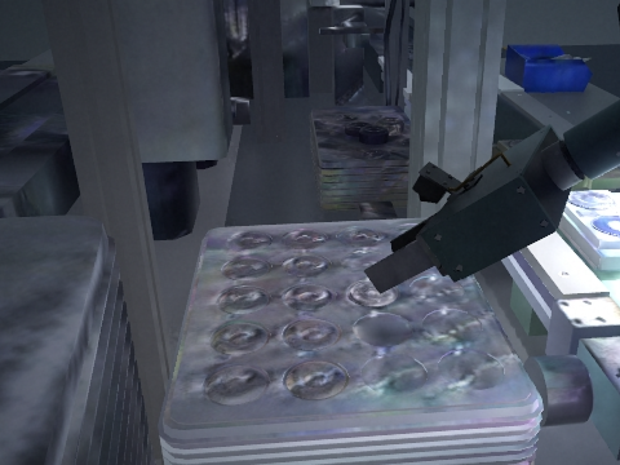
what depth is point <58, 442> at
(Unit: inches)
Approximately 9.0 inches.
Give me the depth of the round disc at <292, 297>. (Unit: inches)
Approximately 23.1 inches.
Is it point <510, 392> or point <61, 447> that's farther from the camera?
Point <510, 392>.
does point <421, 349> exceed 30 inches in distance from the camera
No.
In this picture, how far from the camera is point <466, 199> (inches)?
Approximately 18.0 inches.
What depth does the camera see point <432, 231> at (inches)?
Approximately 17.6 inches.
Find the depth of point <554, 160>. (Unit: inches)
Approximately 17.7 inches.
